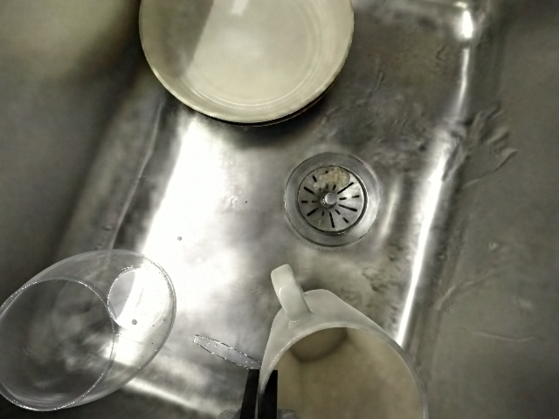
Compute the norm of the vector from the sink strainer at (325, 209) to the clear utensil at (236, 359).
a) 34 mm
b) 111 mm
c) 201 mm
d) 61 mm
c
Compute the norm of the vector from the glass bowl at (69, 356) to point (319, 358).
a) 160 mm
b) 70 mm
c) 241 mm
d) 106 mm
c
Compute the norm of the vector from point (417, 16) to point (196, 240).
a) 90 mm
b) 387 mm
c) 187 mm
d) 43 mm
b
Compute the norm of the vector from point (152, 96) to point (549, 49).
a) 759 mm
b) 109 mm
c) 398 mm
d) 208 mm
c
